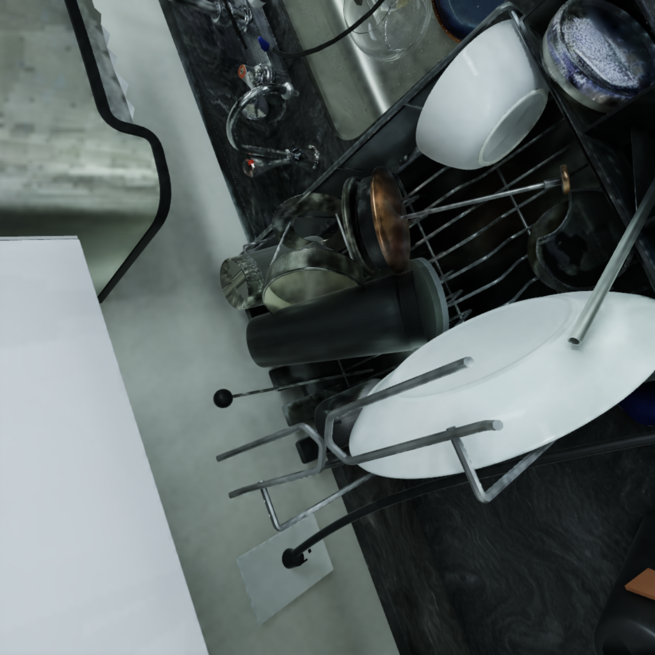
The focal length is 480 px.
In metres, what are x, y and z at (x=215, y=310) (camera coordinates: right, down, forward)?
(-0.141, -0.021, 0.601)

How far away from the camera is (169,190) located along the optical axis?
37.8cm

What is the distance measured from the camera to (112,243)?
39.6cm

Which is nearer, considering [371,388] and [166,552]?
[166,552]

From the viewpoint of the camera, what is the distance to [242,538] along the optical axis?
517mm

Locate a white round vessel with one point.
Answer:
(467, 125)

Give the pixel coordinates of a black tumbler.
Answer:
[421, 300]

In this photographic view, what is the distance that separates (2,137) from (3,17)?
9.4 centimetres

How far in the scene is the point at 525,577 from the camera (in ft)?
1.869

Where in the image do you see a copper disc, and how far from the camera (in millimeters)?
[383,222], 419 millimeters

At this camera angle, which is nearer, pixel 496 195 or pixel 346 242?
pixel 496 195

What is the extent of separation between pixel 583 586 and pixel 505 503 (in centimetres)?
11.1

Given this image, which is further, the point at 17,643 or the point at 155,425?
the point at 155,425

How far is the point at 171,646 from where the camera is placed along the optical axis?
5.98 inches

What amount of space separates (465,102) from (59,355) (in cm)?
32.2

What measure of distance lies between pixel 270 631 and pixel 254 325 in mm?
322

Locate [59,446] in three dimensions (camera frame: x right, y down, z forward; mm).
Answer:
(-86, 38, 152)

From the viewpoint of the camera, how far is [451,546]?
0.637 meters

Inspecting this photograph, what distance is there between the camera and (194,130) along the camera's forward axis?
689 mm

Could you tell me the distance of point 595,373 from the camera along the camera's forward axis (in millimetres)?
253
